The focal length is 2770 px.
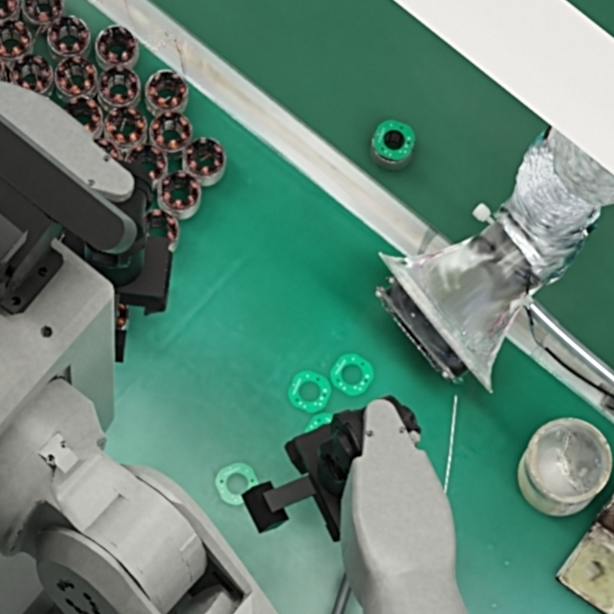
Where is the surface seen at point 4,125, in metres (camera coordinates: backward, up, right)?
(-2.112, 0.137, -0.229)

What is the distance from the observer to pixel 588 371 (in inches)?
113.44

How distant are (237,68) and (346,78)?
11.7 centimetres

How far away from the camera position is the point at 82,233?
210.2cm

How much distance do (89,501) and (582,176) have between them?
0.624 metres

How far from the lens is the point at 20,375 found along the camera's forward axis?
2.154 meters

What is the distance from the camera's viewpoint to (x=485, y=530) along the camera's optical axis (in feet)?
9.283

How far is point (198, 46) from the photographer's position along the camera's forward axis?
295.3cm

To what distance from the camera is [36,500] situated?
2192mm

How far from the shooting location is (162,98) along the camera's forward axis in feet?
9.633

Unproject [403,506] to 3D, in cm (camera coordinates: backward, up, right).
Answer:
(-248.2, -17.9, 8.7)

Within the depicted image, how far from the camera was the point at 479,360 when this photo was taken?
9.024 ft

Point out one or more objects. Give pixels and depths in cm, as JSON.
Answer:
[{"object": "silver flexible duct", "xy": [564, 188], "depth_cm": 264.1}]

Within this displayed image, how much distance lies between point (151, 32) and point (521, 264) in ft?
1.626
